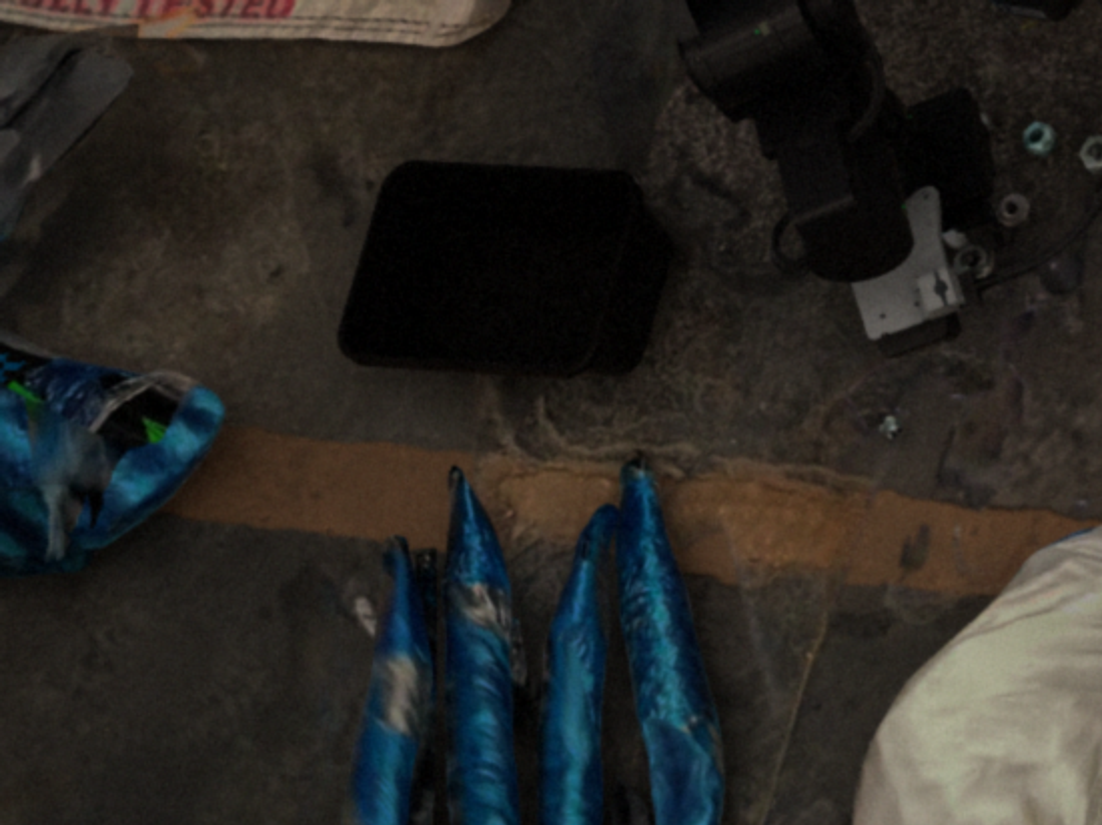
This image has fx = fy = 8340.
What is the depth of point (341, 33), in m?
4.757
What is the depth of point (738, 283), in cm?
456.4
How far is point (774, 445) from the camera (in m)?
4.513
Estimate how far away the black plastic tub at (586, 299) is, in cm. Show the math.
True span ≈ 17.5 cm
Opposite edges: (357, 262), (664, 277)
Apparent span = √((664 − 357)² + (277 − 262)²) = 307 px
Distance = focal length × true span ÷ apparent span = 8340 × 17.5 ÷ 307 = 475.4 cm
